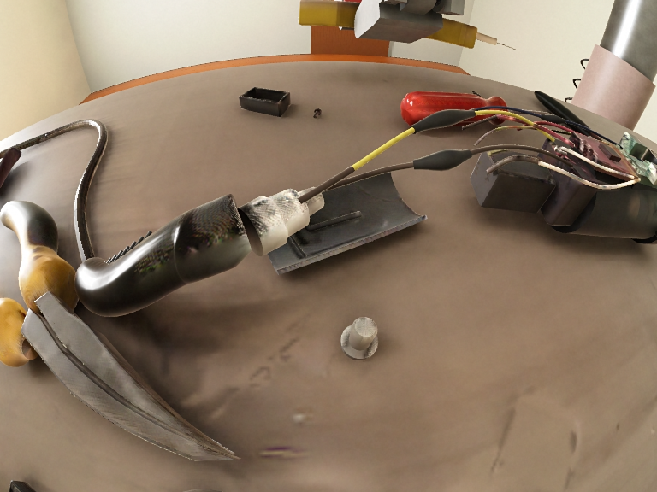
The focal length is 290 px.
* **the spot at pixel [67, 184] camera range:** 4.3 inches
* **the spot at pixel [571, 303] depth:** 3.2 inches
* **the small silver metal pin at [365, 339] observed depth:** 2.5 inches
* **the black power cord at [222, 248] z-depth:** 1.9 inches
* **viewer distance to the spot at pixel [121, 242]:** 3.5 inches
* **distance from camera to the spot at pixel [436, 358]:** 2.8 inches
